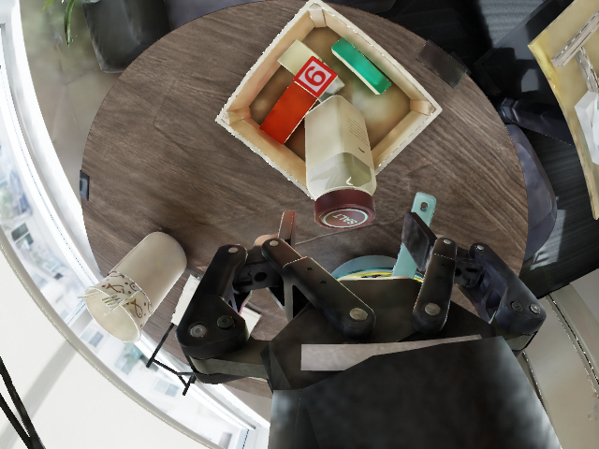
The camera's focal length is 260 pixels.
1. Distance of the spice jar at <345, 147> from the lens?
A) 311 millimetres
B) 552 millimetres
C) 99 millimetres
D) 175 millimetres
D
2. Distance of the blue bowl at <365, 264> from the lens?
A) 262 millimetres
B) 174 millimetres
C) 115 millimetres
A
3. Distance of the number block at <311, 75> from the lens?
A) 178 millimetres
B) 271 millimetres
A
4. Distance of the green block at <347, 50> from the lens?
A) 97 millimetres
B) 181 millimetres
B
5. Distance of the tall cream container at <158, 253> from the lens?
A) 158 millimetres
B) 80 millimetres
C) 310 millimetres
C
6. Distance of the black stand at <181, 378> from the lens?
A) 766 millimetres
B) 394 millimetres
B
